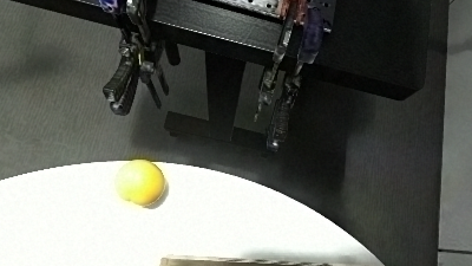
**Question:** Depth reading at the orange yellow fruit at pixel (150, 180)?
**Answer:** Around 357 mm.

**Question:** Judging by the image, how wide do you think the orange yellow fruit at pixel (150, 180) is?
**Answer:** Around 61 mm, I'd say.

